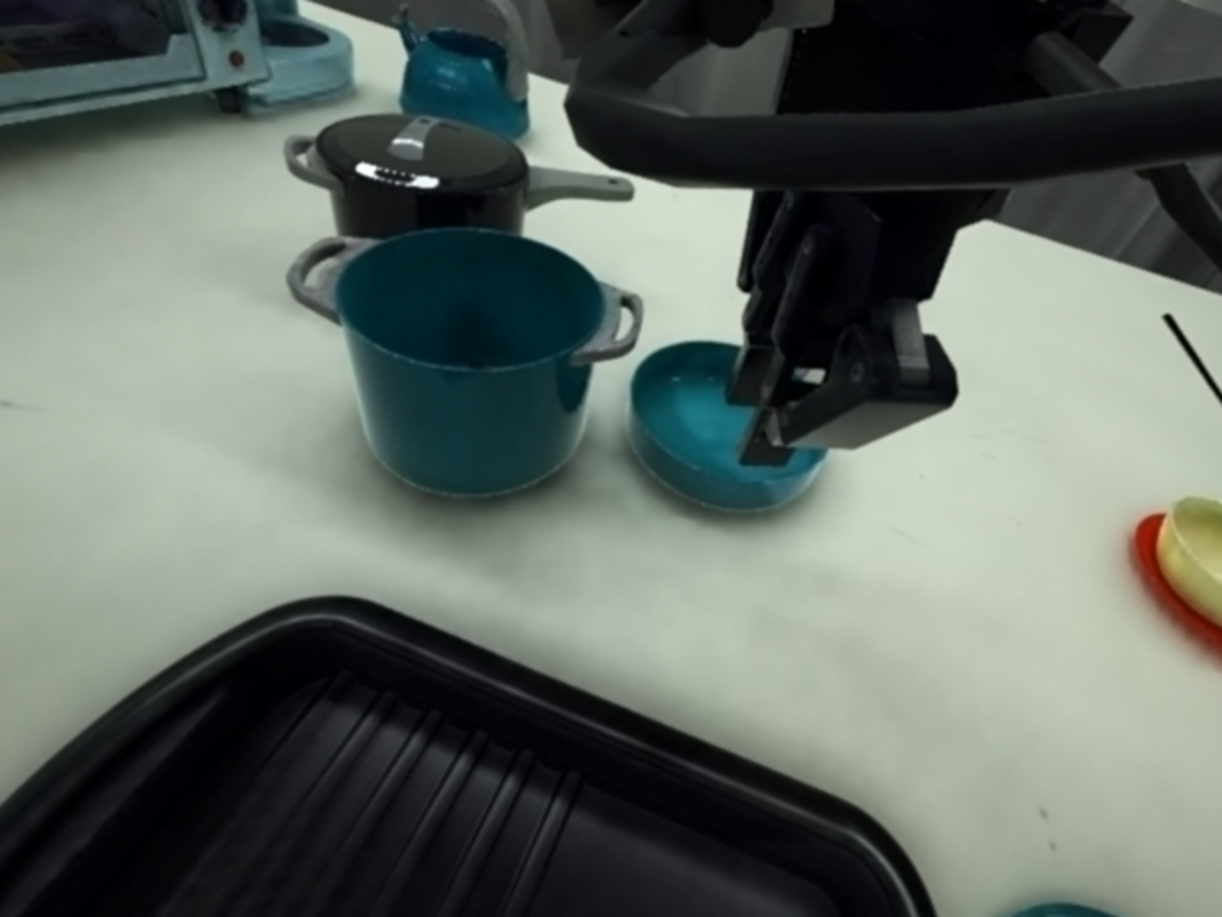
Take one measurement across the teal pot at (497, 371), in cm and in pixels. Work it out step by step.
Actual size ≈ 12.6 cm
Opposite edges: (376, 455), (505, 233)
Apparent size = √((505 − 376)² + (455 − 233)²) = 257 px
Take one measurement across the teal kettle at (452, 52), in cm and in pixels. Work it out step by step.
Actual size ≈ 11.6 cm
Opposite edges: (407, 54), (529, 51)
Apparent size = √((529 − 407)² + (54 − 51)²) = 122 px
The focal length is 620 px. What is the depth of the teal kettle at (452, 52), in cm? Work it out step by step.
Depth = focal length × actual size ÷ apparent size = 620 × 11.6 ÷ 122 = 59.0 cm
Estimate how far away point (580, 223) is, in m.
0.521
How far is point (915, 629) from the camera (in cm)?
28.9
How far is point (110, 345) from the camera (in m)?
0.312
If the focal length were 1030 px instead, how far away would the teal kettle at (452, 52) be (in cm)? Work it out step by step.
Depth = focal length × actual size ÷ apparent size = 1030 × 11.6 ÷ 122 = 97.9 cm
